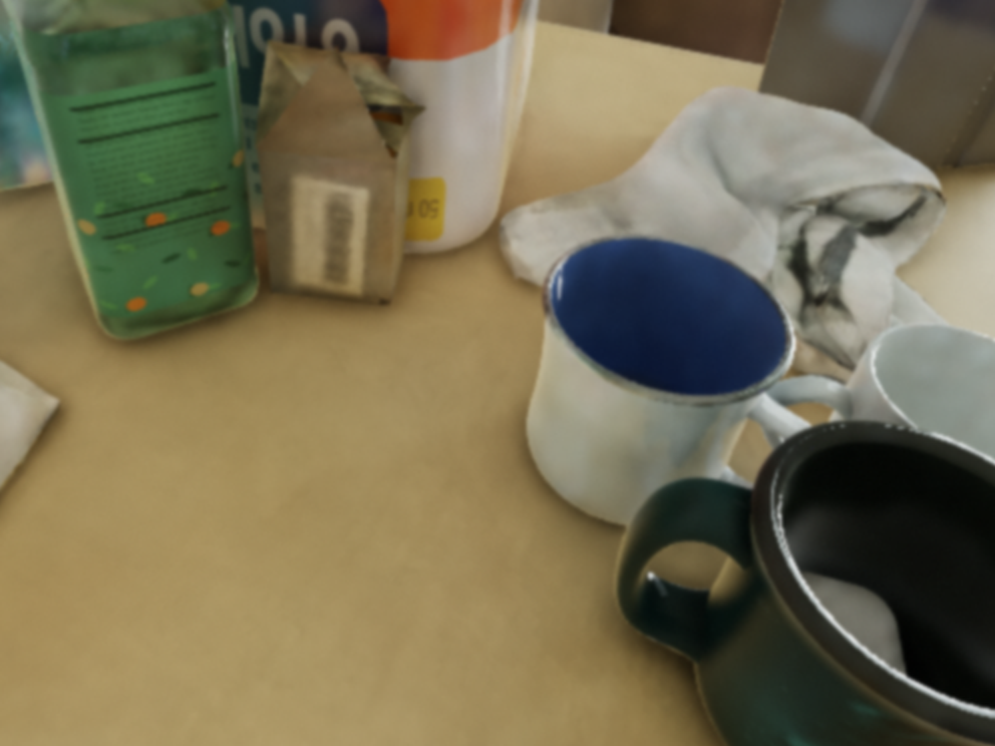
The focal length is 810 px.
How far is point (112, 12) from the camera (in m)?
0.322
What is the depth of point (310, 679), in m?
0.291
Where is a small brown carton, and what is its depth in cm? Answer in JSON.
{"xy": [347, 204], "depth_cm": 40.6}
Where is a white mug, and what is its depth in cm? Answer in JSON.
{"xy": [680, 403], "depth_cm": 28.7}
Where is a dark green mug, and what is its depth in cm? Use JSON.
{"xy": [804, 693], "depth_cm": 23.5}
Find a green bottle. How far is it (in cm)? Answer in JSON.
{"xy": [84, 48], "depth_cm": 31.8}
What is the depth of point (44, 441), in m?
0.366
